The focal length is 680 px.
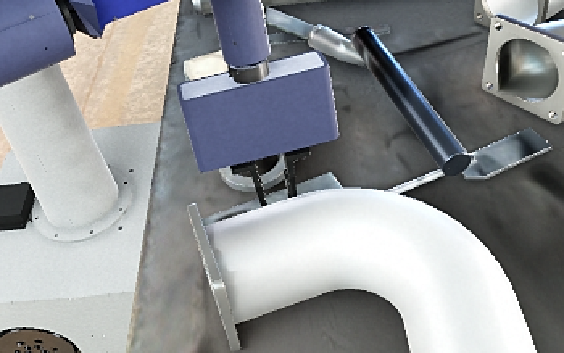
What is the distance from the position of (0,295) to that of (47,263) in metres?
0.119

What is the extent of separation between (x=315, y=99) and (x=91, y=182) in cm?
98.3

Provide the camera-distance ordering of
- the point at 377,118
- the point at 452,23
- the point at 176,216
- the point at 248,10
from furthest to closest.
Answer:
the point at 452,23
the point at 377,118
the point at 176,216
the point at 248,10

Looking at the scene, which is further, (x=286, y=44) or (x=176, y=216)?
(x=286, y=44)

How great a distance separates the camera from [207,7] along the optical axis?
1040 mm

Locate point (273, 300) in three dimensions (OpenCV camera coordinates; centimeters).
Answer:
(-0.8, 11.3, 62.4)

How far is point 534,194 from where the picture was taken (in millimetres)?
742

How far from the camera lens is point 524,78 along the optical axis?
77.0 centimetres

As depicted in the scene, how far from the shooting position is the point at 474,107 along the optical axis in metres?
0.847

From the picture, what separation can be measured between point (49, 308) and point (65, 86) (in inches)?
19.53

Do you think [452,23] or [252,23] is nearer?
[252,23]

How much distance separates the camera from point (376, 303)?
0.673 metres

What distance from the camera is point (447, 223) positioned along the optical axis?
0.615 meters

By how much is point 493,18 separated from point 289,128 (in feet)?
0.977

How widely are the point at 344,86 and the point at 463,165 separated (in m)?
0.267

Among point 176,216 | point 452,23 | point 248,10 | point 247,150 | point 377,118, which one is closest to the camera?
point 248,10

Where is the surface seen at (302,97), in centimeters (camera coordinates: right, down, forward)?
(2.0, -7.8, 66.3)

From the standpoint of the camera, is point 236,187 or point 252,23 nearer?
point 252,23

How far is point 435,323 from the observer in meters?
0.553

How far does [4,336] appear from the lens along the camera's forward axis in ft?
5.170

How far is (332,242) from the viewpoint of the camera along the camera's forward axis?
0.620m

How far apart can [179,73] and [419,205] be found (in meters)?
0.472

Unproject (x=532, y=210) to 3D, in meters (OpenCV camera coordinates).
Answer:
(0.263, 0.035, 0.728)
